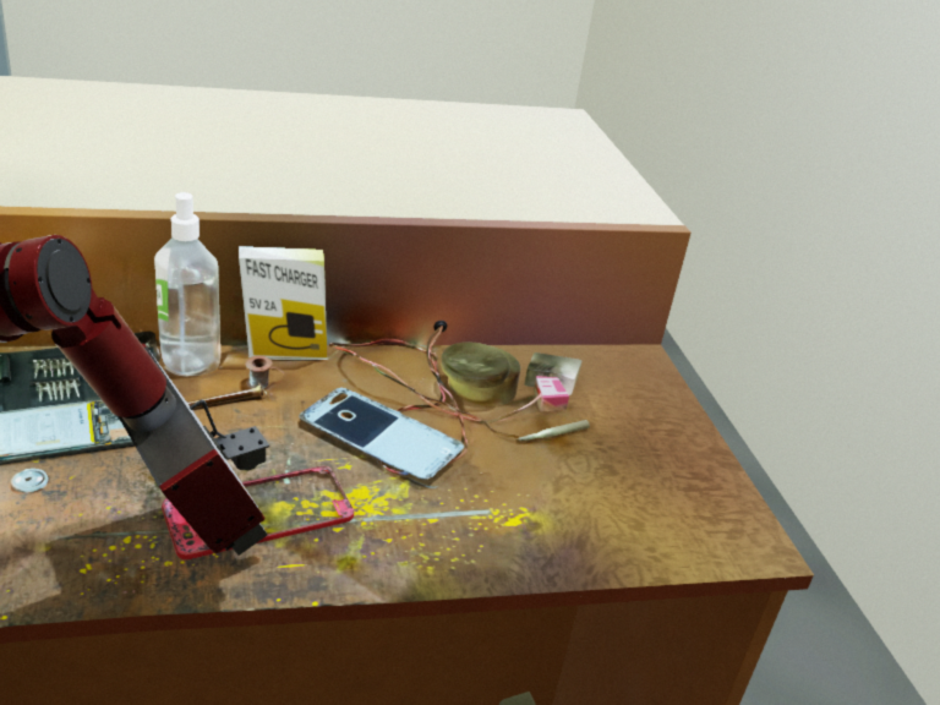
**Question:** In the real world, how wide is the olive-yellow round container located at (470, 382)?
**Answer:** 85 mm

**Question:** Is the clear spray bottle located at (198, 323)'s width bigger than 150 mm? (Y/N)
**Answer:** N

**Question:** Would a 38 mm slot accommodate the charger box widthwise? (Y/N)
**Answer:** N

